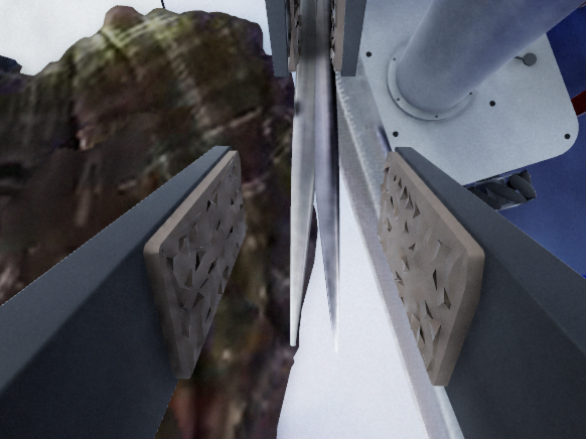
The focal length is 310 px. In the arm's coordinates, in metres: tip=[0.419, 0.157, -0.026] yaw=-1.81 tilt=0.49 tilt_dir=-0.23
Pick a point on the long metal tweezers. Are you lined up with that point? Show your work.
Long metal tweezers: pixel (324, 175)
Where the gripper would land: (311, 199)
Error right in the image ≈ 0.004 m
Error up in the image ≈ 0.008 m
Image right, in the arm's axes = (cos(yaw), sin(yaw)) = (cos(-1.81), sin(-1.81)) = (-0.237, -0.972)
Image up, in the arm's axes = (-sin(yaw), cos(yaw)) = (0.972, -0.237)
Move = error right × image right + error up × image up = 0.004 × (-0.237, -0.972) + 0.008 × (0.972, -0.237) = (0.007, -0.006) m
Goal = tip + move = (0.419, 0.157) + (0.007, -0.006) = (0.426, 0.151) m
Distance to move = √(0.007² + (-0.006)²) = 0.009 m
Lined up (within 0.02 m)? 0.009 < 0.02, so yes
